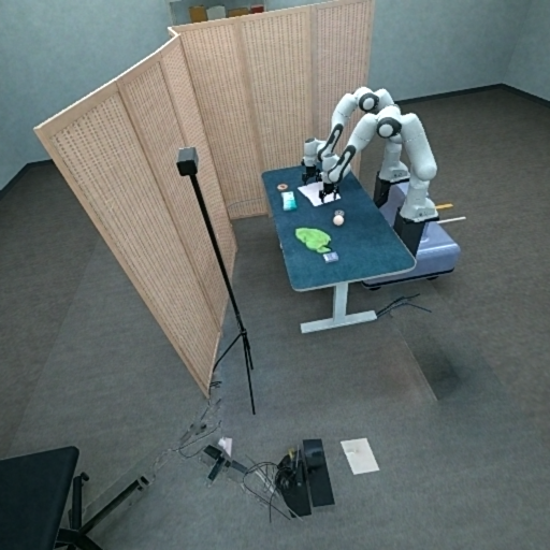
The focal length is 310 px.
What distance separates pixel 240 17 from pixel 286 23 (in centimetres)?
33.6

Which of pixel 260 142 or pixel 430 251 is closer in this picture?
pixel 430 251

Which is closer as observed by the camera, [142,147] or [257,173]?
[142,147]

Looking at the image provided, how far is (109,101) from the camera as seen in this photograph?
1.093m

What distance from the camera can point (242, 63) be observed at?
2.346m

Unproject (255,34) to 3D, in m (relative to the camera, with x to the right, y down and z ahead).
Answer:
(-0.145, -1.757, 2.242)

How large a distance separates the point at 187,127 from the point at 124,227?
0.972 m

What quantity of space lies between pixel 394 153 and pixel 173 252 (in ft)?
5.417

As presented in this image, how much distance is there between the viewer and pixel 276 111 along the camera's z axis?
263.3 cm

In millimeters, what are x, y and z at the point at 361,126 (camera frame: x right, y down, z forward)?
(469, -807, 1662)

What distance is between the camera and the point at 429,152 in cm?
164.3

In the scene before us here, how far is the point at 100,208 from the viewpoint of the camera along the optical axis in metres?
1.040

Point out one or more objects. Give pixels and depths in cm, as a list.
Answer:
- green cloth [319, 242]: 186.5 cm

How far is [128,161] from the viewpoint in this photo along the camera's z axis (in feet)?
3.941

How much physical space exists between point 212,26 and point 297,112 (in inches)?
34.57

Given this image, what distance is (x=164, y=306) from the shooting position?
1467mm

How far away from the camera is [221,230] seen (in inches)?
98.10
